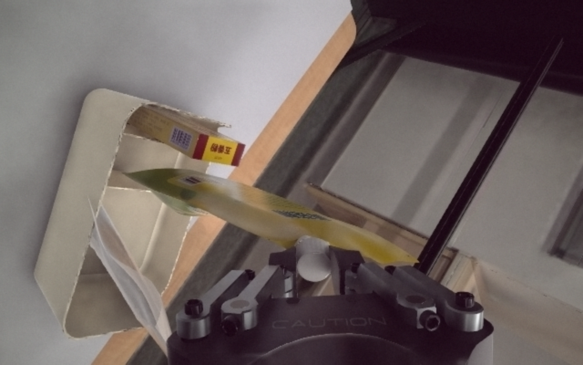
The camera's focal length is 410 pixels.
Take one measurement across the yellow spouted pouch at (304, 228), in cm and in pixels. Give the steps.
Physical size ≈ 21.9 cm
Opposite edges: (132, 172), (399, 260)
Size in the image = √((399 - 132)² + (260 - 172)²) = 281 px
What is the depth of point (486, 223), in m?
1.363
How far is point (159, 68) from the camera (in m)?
0.442
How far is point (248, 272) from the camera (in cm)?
16.3
